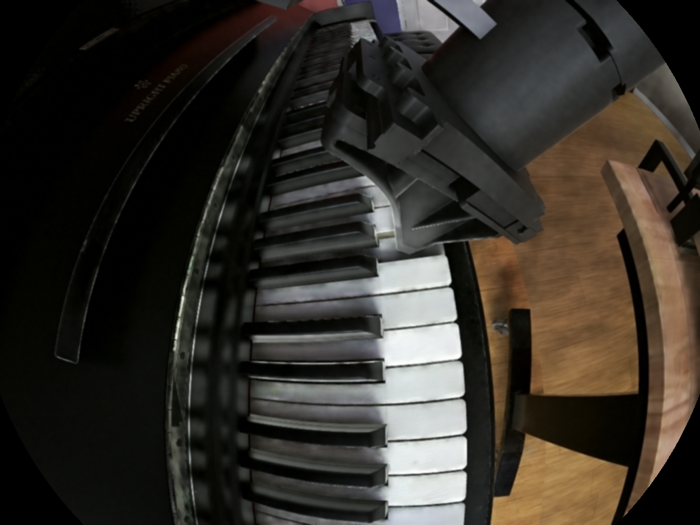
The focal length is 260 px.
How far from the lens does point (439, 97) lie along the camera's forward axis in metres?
0.06

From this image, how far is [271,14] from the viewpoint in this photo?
353 mm

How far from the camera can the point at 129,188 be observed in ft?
0.29

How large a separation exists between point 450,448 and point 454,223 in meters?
0.13

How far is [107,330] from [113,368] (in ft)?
0.07

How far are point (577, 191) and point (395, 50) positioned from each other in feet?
4.83

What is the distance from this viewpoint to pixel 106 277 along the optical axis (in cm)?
9.8

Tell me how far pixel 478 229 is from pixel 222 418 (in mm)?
193

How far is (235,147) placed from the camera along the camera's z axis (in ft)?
0.61

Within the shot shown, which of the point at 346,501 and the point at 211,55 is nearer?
the point at 346,501

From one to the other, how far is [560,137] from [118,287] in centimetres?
21.0

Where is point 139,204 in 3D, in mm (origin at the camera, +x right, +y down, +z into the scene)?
(-133, -37, 122)

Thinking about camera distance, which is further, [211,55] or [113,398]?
[211,55]

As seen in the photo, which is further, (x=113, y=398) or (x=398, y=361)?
(x=398, y=361)

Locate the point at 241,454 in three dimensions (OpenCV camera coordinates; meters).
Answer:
(-0.073, 0.130, 0.129)

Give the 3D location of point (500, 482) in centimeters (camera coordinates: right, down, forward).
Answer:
(44.2, 64.4, 46.5)

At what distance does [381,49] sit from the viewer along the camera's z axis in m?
0.08

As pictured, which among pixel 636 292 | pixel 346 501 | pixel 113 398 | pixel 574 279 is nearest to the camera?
pixel 113 398

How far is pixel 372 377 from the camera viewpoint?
0.451ft

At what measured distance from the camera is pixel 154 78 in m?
0.15

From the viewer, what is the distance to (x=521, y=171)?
0.08 meters

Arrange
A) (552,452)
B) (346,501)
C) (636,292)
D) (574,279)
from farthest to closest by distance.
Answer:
(574,279), (552,452), (636,292), (346,501)

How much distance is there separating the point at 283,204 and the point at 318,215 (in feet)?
0.15
